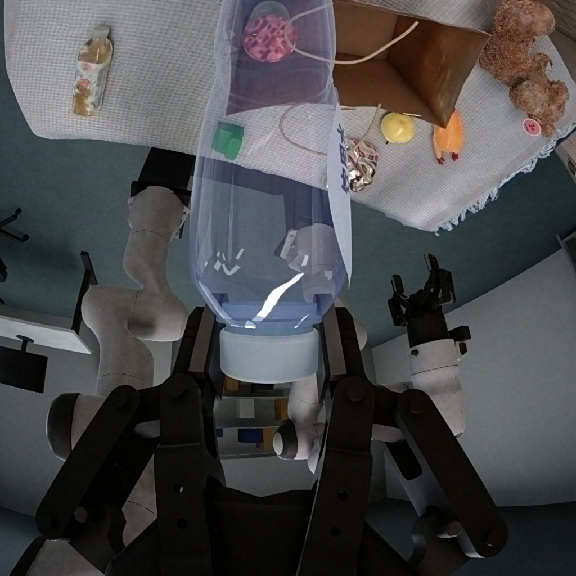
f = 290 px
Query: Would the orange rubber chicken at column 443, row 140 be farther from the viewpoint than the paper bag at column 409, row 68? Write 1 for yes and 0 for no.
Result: 1
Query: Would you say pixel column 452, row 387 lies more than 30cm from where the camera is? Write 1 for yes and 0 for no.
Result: 1
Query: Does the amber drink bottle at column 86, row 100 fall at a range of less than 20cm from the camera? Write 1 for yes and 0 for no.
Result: 0
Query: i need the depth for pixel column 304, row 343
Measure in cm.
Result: 8.9cm
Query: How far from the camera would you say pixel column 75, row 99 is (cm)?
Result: 37.0cm
